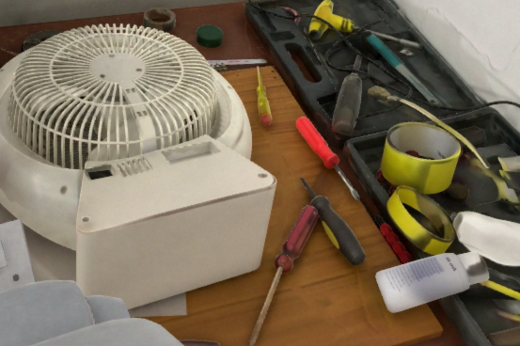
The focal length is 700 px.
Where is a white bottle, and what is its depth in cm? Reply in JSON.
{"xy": [450, 279], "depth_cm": 67.0}
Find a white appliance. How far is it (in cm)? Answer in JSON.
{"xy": [156, 209], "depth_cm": 59.3}
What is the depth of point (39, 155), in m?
0.69
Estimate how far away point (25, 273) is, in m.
0.40
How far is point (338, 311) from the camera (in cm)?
68.2
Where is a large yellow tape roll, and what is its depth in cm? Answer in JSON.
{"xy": [433, 143], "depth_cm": 86.8}
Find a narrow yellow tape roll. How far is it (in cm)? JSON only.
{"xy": [399, 221], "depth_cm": 74.2}
